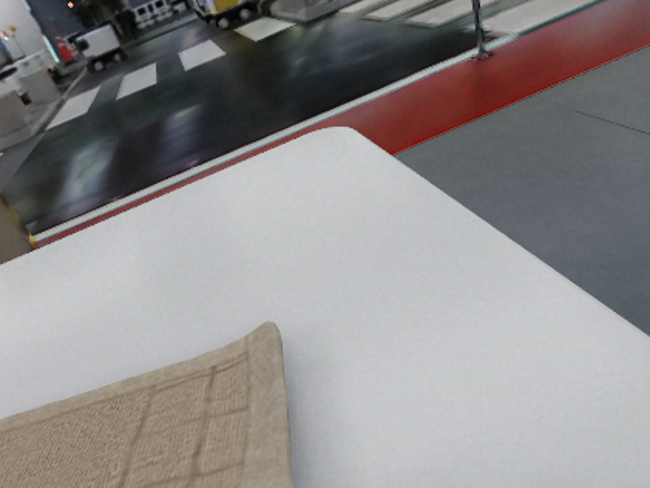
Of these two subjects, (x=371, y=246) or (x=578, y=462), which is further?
(x=371, y=246)

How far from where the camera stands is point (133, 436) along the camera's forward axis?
20.4cm

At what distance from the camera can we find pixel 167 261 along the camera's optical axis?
352 mm

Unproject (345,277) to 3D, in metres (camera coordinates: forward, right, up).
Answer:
(0.277, 0.010, -0.018)

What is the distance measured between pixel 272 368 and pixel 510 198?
5.437ft

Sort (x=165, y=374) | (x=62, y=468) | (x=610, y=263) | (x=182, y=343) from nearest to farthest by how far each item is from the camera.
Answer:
(x=62, y=468) → (x=165, y=374) → (x=182, y=343) → (x=610, y=263)

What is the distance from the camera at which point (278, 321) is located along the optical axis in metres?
0.261

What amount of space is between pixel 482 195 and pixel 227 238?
5.146 ft

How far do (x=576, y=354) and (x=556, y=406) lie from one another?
2.6 cm

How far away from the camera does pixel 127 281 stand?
344mm

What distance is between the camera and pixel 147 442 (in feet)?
0.650

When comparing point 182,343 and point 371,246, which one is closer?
point 182,343

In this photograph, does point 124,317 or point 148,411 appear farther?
point 124,317

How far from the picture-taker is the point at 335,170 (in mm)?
394

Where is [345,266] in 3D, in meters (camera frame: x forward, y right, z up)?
(0.285, 0.010, -0.013)

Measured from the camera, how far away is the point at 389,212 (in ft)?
1.048

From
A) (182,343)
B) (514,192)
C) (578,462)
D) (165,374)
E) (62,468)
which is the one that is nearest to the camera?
(578,462)

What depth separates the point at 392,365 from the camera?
21.7 centimetres

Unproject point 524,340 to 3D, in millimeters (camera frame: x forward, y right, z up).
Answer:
(210, 78, -39)

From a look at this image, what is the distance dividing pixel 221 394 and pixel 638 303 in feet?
4.157

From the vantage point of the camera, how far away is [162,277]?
33.5 cm

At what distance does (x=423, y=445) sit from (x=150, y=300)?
0.201 meters

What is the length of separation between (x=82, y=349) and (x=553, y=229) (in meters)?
1.482
